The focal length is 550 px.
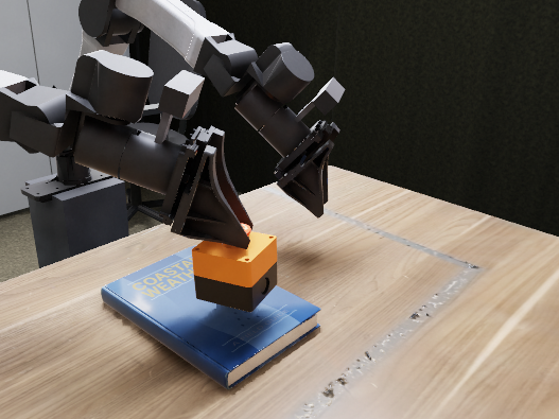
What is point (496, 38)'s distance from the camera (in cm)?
205.1

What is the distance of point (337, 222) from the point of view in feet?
3.264

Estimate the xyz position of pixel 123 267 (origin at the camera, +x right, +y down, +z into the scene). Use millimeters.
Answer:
(-232, 87, 823)

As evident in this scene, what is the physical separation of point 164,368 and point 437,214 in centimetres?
62.0

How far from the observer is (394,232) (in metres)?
0.963

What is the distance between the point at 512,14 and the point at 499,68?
0.194 meters

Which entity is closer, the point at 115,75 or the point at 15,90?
the point at 115,75

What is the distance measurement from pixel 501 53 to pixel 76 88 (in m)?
1.884

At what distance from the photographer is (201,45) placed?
794mm

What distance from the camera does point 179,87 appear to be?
21.13 inches

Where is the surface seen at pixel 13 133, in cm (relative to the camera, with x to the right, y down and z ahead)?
(-27.3, -7.8, 56.7)

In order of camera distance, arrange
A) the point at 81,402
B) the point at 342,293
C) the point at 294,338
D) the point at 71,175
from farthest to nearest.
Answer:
1. the point at 71,175
2. the point at 342,293
3. the point at 294,338
4. the point at 81,402

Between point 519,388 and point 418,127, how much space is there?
1900mm

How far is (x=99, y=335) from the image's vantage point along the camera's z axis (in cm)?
67.4

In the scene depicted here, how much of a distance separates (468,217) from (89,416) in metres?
0.748

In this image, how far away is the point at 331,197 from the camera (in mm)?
1098

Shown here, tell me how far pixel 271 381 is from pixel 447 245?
0.447 meters

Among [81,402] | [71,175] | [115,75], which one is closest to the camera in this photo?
[115,75]

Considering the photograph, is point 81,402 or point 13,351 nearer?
point 81,402

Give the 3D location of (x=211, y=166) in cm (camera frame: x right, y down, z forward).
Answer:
(-6.8, -4.4, 55.5)

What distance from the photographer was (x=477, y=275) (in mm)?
839

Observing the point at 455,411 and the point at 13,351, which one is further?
the point at 13,351

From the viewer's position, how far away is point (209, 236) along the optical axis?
604 mm
